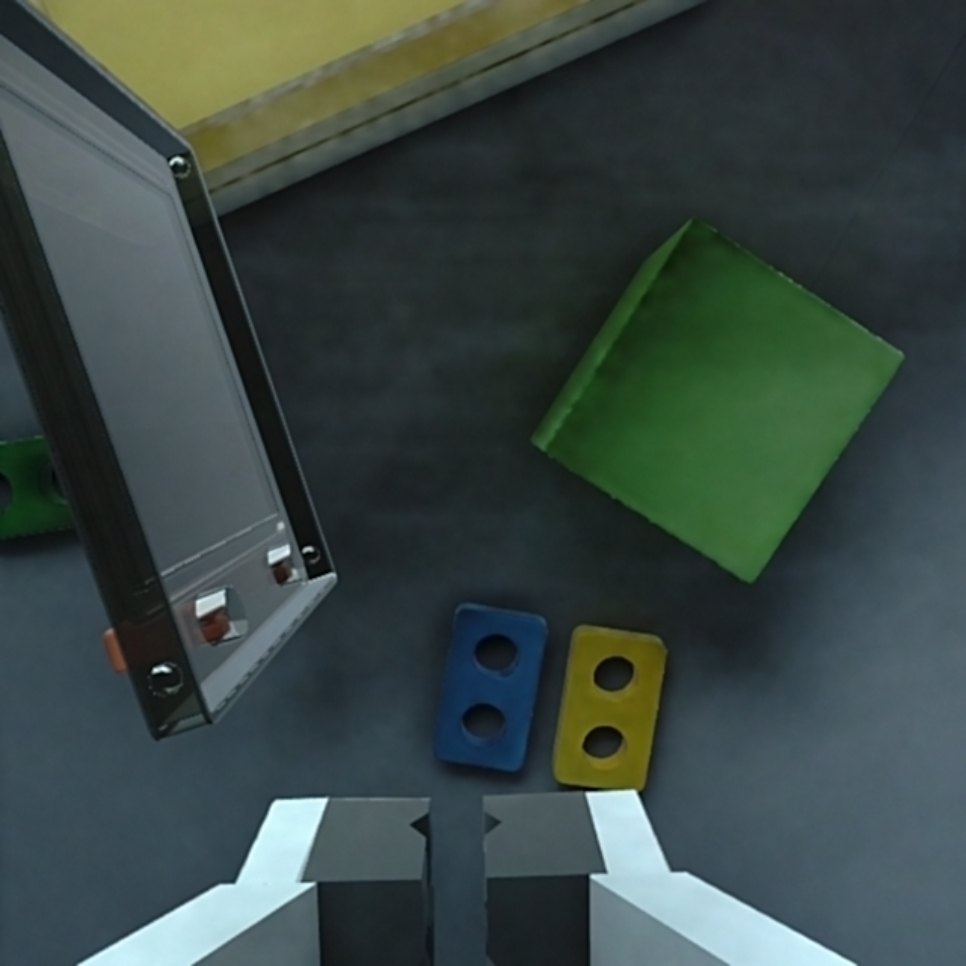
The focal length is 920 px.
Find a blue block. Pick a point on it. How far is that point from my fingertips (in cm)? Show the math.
Where the fingertips would meet: at (459, 858), depth ≈ 9.1 cm
Blue block: at (515, 698), depth ≈ 25.7 cm
Ahead = object depth − fingertip depth = 25.7 − 9.1 = 16.6 cm
Right of the fingertips ≈ 1.1 cm
Down from the fingertips ≈ 2.3 cm
Total distance = √(ahead² + right² + down²) = √(16.6² + 1.1² + 2.3²) = 16.8 cm
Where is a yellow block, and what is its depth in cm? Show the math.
Pixel: (566, 764)
Opposite edges: (596, 787), (621, 631)
Span in pixels = √((621 − 596)² + (787 − 631)²) = 158 px
Real span ≈ 4.5 cm
Depth = focal length × real span ÷ span in pixels = 920 × 4.5 ÷ 158 = 26.2 cm
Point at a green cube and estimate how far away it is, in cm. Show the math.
Pixel: (695, 402)
Opposite edges: (639, 514), (792, 282)
Span in pixels = √((792 − 639)² + (514 − 282)²) = 278 px
Real span ≈ 5.9 cm
Depth = focal length × real span ÷ span in pixels = 920 × 5.9 ÷ 278 = 19.5 cm
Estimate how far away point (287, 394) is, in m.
0.26
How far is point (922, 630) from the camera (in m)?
0.26
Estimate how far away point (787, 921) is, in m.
0.27
